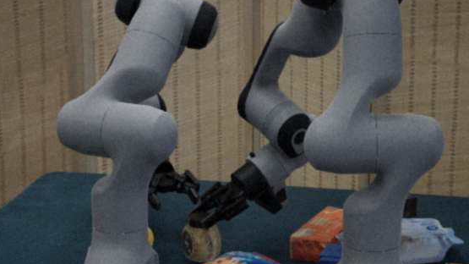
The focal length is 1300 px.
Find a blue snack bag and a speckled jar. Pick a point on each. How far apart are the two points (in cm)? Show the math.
Blue snack bag: pixel (259, 263), depth ≈ 272.6 cm
Speckled jar: pixel (199, 241), depth ≈ 278.2 cm
Difference across the image ≈ 13.5 cm
Depth difference = 278.2 − 272.6 = 5.6 cm
Straight-line distance = √(difference across the image² + depth difference²) = √(13.5² + 5.6²) = 14.6 cm
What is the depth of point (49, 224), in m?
3.084
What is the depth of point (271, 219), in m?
3.090
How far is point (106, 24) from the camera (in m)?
3.448
